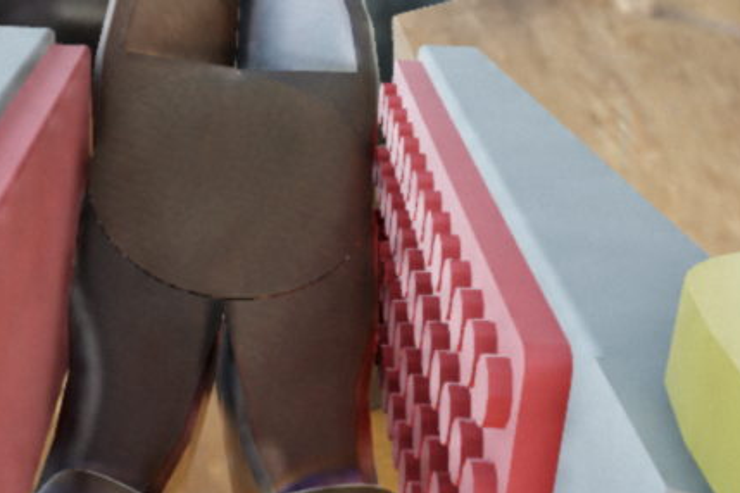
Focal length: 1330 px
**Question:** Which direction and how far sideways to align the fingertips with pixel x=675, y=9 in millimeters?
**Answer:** Right by 62 millimeters.

